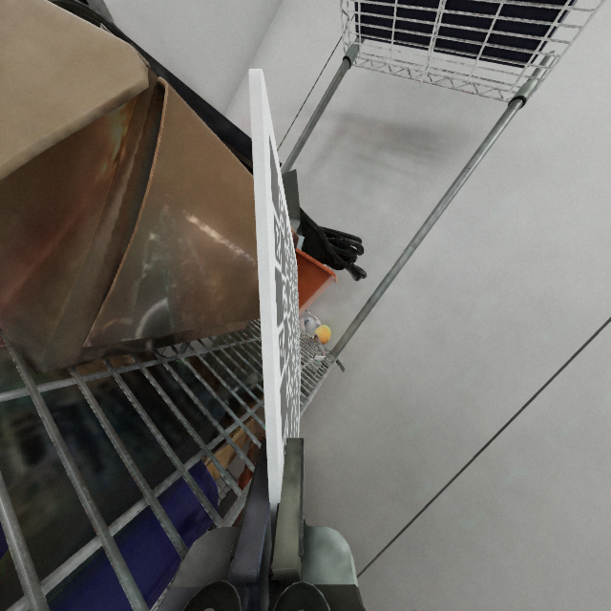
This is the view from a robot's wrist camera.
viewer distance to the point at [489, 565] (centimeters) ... 46.7
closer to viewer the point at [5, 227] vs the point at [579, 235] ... point at [5, 227]
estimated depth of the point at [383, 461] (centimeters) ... 56.3
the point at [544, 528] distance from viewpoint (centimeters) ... 43.9
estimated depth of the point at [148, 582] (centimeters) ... 28.9
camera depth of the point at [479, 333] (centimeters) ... 50.4
